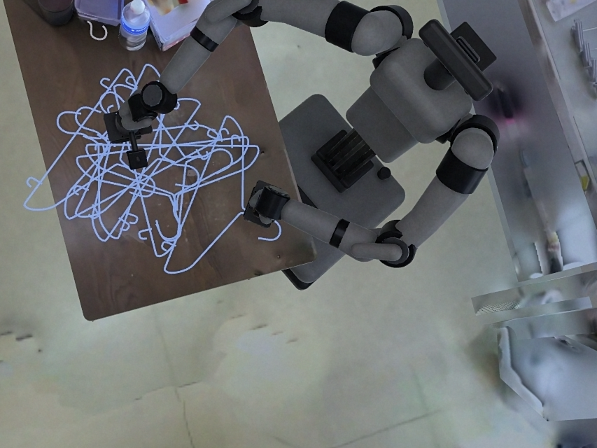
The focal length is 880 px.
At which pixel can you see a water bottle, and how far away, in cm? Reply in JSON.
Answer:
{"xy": [134, 28], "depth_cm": 208.9}

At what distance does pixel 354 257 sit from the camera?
1900mm

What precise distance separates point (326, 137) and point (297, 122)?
0.354 feet

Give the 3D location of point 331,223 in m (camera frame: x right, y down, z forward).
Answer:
(0.071, -0.001, 1.892)

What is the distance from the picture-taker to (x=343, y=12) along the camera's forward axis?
173.0cm

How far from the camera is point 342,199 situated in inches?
113.93

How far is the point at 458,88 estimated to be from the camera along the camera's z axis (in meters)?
1.817

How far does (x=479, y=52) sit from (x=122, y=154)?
88.6cm

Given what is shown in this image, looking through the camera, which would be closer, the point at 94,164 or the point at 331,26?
the point at 331,26

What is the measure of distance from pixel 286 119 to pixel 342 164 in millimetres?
287

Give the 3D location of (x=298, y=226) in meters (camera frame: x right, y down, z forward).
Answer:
(0.000, 0.005, 1.910)

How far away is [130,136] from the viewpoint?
200.3 centimetres

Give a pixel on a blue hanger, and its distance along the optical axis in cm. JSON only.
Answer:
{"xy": [198, 156], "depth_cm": 215.0}

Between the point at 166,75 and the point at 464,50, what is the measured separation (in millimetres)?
625

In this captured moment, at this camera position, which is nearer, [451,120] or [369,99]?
[451,120]

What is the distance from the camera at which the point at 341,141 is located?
2632 millimetres

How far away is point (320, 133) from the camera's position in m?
2.917

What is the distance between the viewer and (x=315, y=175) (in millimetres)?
2888

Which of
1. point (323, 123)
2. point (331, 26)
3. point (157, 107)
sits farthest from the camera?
point (323, 123)
